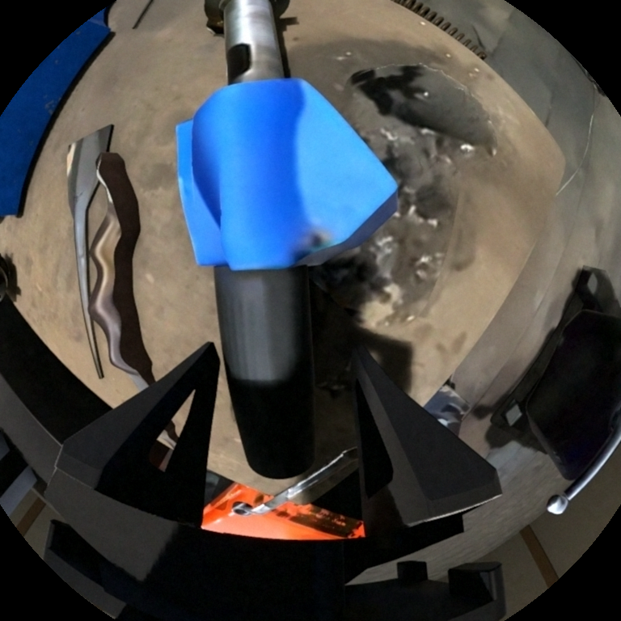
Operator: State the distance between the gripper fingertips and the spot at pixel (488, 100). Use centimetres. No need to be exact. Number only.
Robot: 21
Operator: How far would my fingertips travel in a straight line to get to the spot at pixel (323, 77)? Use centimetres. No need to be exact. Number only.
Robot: 15
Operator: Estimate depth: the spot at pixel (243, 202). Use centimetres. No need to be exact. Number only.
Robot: 7
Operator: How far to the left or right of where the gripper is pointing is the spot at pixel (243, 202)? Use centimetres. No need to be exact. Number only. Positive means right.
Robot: -1
